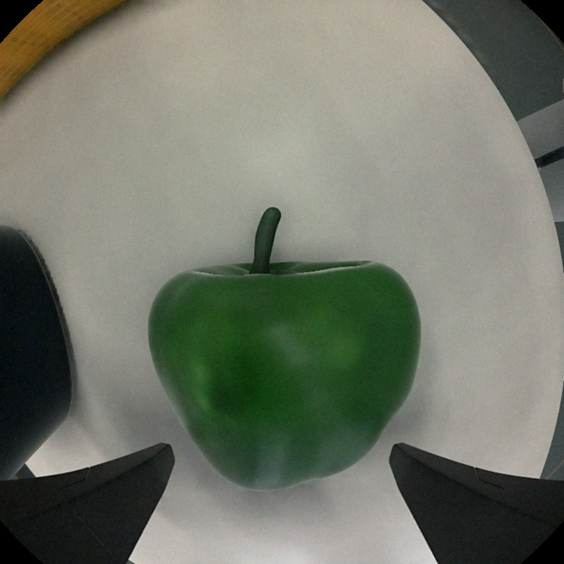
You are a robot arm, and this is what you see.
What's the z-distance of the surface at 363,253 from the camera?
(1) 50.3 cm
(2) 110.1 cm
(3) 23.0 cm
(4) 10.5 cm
(4)
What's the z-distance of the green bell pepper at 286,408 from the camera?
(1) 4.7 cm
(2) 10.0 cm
(1)
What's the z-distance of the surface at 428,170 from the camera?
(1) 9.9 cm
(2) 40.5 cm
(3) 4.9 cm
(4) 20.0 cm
(1)
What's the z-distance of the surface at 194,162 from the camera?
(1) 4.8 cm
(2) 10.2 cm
(2)
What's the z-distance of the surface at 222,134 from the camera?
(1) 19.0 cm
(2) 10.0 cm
(2)
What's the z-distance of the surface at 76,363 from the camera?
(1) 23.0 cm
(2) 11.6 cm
(2)
